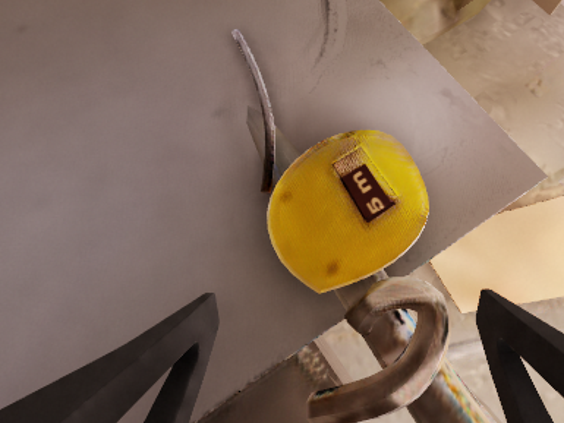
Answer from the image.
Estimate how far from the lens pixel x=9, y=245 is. About 20.5 centimetres.
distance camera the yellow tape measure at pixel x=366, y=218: The depth is 14.7 centimetres.
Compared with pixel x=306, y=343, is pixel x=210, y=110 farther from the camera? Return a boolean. True
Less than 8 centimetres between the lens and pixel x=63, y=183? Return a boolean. False
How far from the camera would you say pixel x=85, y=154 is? Around 21.0 centimetres.
